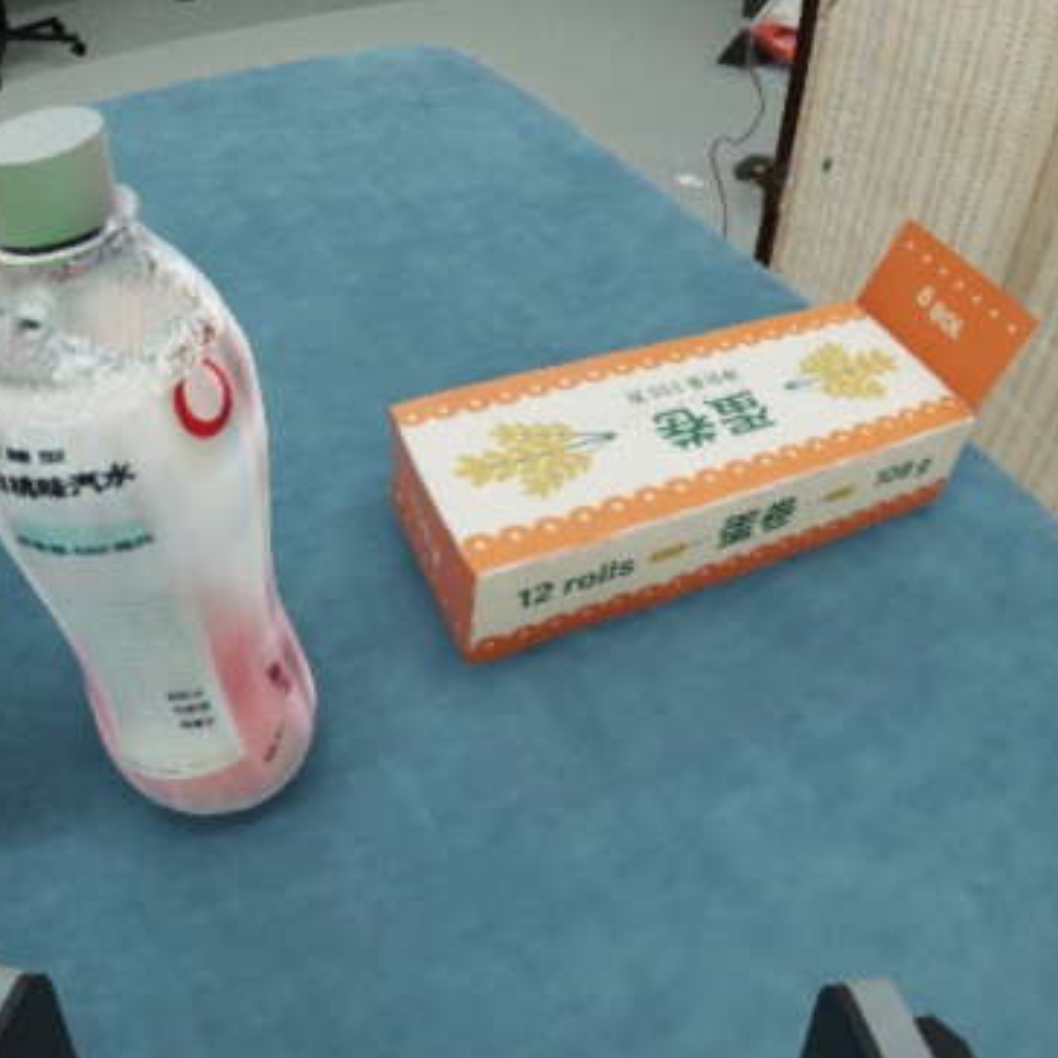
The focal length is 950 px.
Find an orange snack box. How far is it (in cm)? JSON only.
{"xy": [495, 486], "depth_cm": 32.0}
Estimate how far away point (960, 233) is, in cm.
102.5
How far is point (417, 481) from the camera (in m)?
0.329
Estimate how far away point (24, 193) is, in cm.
14.8
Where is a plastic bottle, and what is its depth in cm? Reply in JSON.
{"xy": [97, 326], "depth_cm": 16.2}
